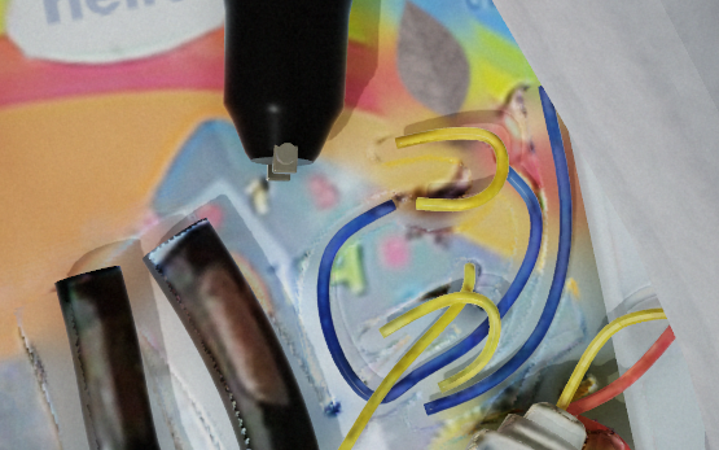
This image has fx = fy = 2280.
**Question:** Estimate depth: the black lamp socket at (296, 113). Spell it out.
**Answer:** Fifty-seven centimetres.

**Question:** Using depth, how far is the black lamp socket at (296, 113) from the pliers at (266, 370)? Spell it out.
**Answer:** Seven centimetres.

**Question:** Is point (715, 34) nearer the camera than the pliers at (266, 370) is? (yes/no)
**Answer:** Yes.

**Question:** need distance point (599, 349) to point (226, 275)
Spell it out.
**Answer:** Ten centimetres.

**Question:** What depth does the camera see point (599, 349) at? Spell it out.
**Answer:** Fifty-seven centimetres.

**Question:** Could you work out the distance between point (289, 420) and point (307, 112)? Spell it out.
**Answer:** Eight centimetres.

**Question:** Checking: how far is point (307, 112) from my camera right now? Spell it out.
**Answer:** Fifty-seven centimetres.

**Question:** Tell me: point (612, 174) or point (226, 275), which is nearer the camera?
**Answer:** Point (612, 174).

